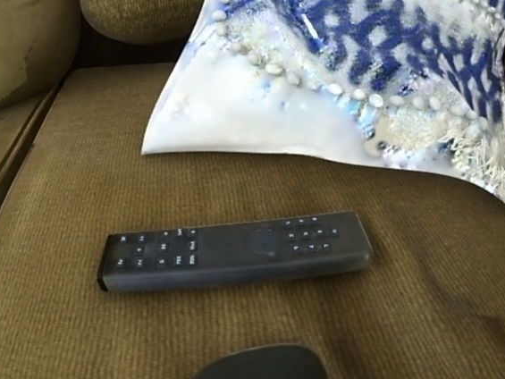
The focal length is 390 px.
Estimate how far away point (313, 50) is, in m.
0.293
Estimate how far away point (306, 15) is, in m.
0.293
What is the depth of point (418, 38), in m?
0.285
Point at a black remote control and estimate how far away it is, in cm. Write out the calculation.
Position in the image: (222, 265)
Endpoints: (99, 266), (369, 240)
Span in the image = √((369 - 99)² + (266 - 240)²) = 271 px
Real span ≈ 17.6 cm
Distance from the camera = focal length × real span / span in the image = 390 × 17.6 / 271 = 25.3 cm
